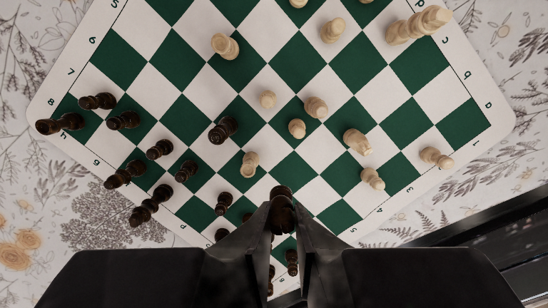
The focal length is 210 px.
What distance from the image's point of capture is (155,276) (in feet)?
0.102

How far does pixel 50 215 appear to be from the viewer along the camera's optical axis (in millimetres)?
246

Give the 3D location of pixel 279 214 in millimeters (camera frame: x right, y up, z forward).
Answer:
(3, -37, 130)

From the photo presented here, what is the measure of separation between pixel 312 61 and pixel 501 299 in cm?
18.7

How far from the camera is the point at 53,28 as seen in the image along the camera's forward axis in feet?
0.600

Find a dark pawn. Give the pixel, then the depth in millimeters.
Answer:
(226,199), 220 millimeters

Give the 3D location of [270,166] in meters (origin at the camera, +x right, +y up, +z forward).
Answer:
(-0.004, -0.013, 0.218)

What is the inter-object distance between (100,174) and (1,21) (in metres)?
0.150

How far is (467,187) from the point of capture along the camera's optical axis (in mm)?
225

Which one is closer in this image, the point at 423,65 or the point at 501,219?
the point at 423,65

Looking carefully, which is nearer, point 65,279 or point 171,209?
point 65,279

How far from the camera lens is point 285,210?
0.132 m

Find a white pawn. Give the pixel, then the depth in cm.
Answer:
(336,26), 15.2 cm

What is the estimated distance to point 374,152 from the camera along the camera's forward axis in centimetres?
21.2

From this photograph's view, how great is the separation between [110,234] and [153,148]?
148mm

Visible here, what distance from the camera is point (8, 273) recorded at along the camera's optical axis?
0.277 meters

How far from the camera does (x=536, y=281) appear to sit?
0.257m

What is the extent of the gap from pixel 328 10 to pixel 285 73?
0.059 meters

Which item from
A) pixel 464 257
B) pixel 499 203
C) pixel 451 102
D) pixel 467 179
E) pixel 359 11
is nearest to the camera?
pixel 464 257
